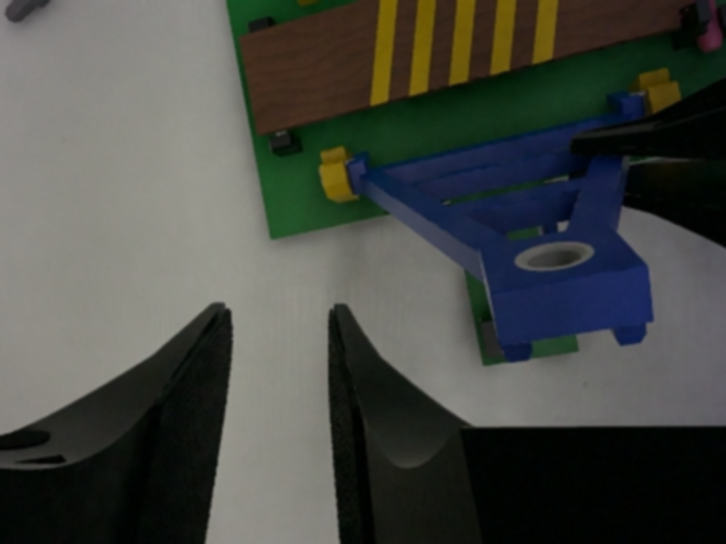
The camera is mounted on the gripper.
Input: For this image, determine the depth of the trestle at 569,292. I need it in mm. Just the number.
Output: 149
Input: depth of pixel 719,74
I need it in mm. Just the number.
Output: 325
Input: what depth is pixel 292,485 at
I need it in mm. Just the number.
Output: 372
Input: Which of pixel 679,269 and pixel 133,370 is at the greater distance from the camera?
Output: pixel 679,269
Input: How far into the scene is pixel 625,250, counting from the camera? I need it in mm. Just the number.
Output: 156
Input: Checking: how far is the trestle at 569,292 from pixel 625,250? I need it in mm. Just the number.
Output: 19
